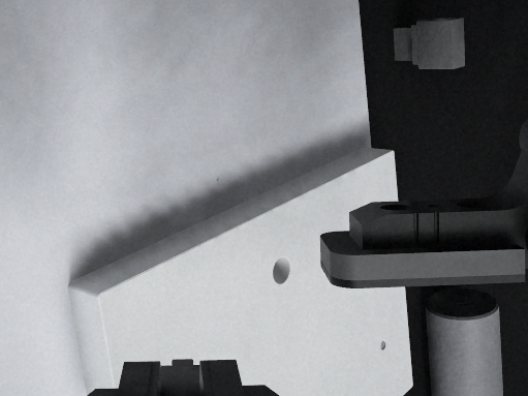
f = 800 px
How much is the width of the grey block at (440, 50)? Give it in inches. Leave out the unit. 0.8
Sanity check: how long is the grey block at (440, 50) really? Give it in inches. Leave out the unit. 1.2
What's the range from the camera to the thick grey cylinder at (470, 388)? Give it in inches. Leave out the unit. 14.4
